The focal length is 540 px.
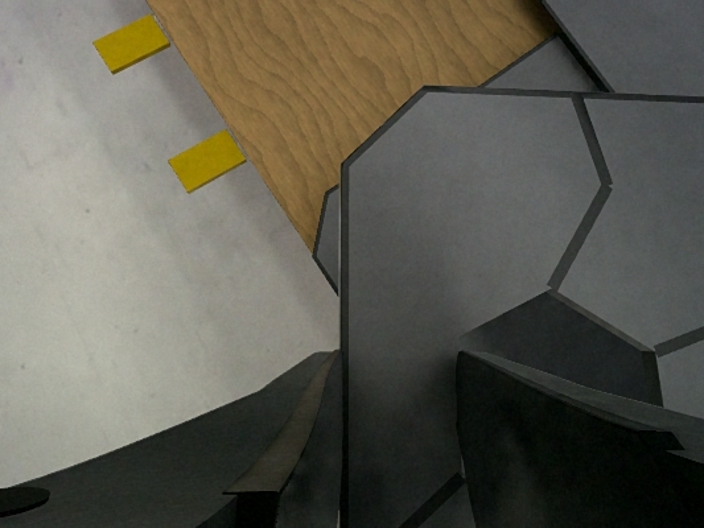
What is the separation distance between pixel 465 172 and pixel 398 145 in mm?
14

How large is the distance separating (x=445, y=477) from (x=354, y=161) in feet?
0.20

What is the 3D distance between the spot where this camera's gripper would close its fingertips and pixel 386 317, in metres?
0.007

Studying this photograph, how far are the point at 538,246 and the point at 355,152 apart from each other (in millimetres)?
39

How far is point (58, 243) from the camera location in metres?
0.29

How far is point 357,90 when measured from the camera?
19.0 centimetres

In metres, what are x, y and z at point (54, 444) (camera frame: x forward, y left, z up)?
(0.275, 0.150, -0.091)

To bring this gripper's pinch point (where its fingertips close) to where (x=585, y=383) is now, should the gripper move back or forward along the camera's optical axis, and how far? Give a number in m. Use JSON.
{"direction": "forward", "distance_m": 0.078}

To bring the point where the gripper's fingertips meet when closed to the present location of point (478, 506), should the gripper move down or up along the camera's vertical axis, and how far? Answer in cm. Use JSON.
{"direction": "down", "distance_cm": 2.3}

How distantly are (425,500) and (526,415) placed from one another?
4.4 centimetres

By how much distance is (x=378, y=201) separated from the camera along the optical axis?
0.10 m

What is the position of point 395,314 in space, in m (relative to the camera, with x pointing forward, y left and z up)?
(0.099, -0.008, -0.009)

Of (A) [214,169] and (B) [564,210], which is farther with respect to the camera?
(A) [214,169]

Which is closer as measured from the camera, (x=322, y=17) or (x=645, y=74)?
(x=645, y=74)

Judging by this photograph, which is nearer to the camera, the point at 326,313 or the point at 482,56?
the point at 482,56

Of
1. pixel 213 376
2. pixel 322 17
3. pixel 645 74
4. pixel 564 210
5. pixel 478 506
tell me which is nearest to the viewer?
pixel 478 506

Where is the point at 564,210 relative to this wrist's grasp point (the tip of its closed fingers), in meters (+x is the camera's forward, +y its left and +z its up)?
(0.010, -0.032, 0.024)

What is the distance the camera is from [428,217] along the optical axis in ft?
0.33

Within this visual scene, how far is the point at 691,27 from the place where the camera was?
6.58 inches

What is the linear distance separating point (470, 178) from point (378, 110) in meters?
0.10

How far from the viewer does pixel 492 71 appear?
0.606 feet

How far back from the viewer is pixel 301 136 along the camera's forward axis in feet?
0.63

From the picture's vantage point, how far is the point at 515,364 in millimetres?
78

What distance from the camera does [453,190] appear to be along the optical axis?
0.10m

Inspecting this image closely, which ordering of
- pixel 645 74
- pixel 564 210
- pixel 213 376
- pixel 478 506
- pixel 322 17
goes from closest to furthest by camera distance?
pixel 478 506 < pixel 564 210 < pixel 645 74 < pixel 322 17 < pixel 213 376

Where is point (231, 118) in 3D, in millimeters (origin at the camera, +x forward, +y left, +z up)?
(196, 43, 53)
